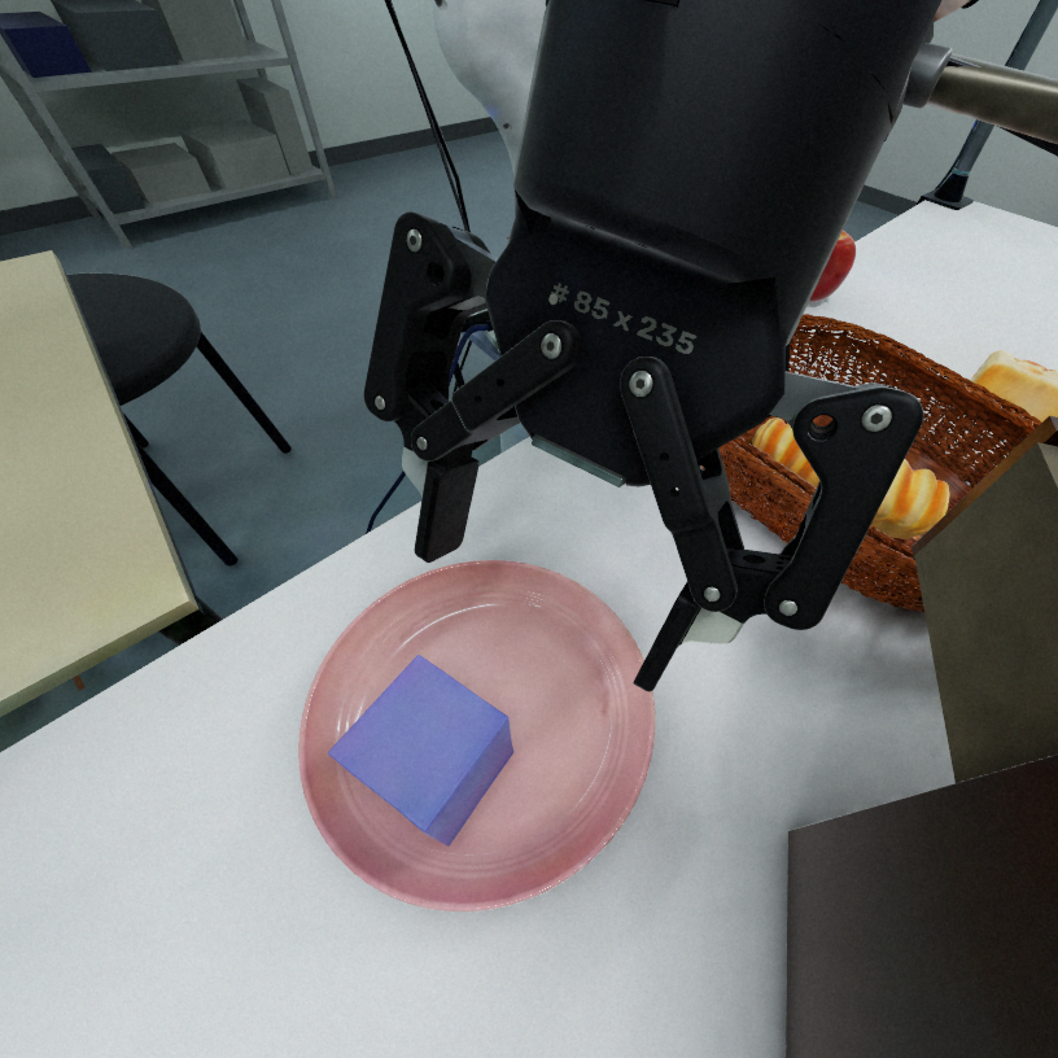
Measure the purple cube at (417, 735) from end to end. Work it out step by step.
Actual size ≈ 7.8 cm
Edge pixels: (374, 700), (486, 790)
Size in pixels = sqrt((486 - 374)^2 + (790 - 700)^2) = 144 px
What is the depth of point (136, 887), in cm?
24.1
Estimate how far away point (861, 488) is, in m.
0.105
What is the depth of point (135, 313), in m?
1.021
